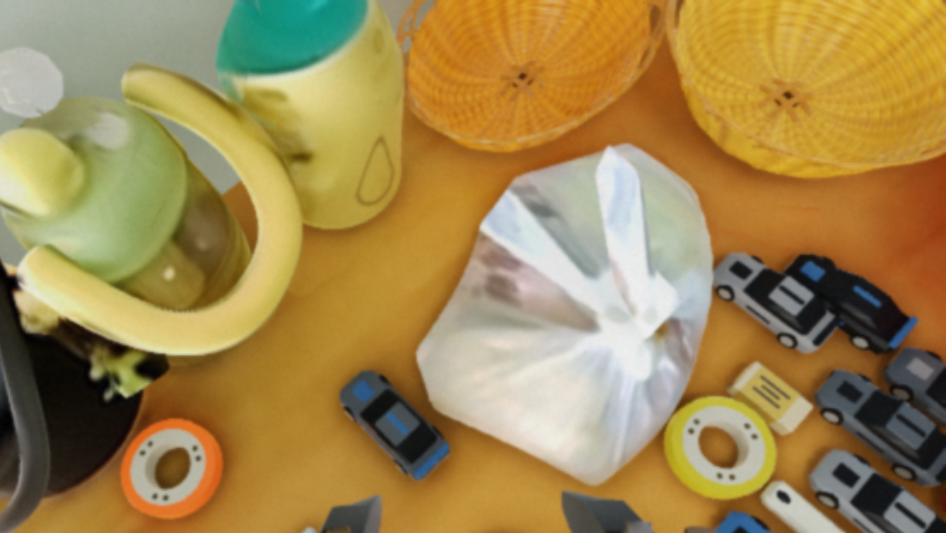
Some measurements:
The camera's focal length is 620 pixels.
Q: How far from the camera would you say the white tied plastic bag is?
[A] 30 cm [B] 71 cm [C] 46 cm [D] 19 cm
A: A
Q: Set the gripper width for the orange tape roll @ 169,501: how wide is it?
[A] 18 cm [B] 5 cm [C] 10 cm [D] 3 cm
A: B
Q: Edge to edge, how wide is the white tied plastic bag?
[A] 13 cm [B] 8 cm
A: A
